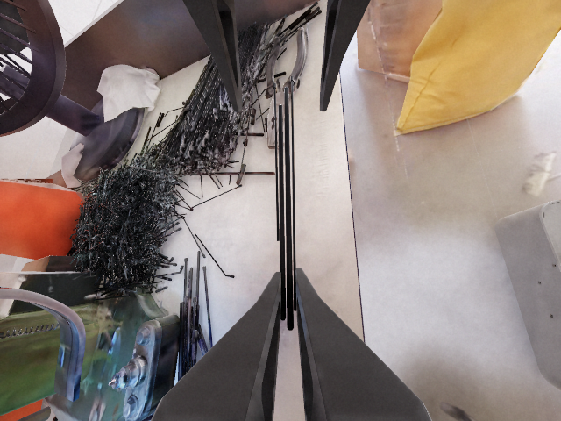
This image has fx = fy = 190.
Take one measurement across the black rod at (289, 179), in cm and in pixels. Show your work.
Physical size ≈ 16.4 cm
Edges: (289, 99), (291, 329)
Size in the image = sqrt((291 - 289)^2 + (329 - 99)^2) = 230 px
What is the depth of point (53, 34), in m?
0.27
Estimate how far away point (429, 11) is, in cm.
67.4
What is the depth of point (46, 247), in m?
0.30
